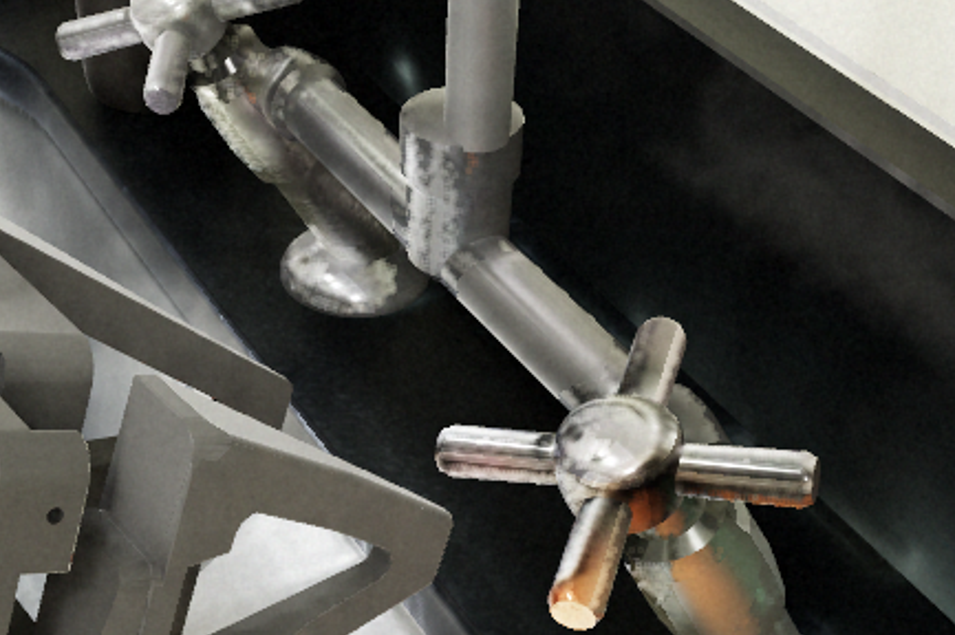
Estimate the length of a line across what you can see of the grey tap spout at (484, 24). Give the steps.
Real size ~ 1.5 cm
Edge pixels: (447, 23), (517, 26)
Size in the image = sqrt((517 - 447)**2 + (26 - 23)**2) = 70 px
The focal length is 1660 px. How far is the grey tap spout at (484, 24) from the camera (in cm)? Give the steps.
Distance from the camera = focal length * real size / size in the image = 1660 * 1.5 / 70 = 35.6 cm
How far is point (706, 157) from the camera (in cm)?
44.2
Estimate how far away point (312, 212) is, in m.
0.49
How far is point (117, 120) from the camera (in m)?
0.59
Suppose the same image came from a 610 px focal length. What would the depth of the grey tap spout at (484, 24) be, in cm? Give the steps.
Distance from the camera = focal length * real size / size in the image = 610 * 1.5 / 70 = 13.1 cm
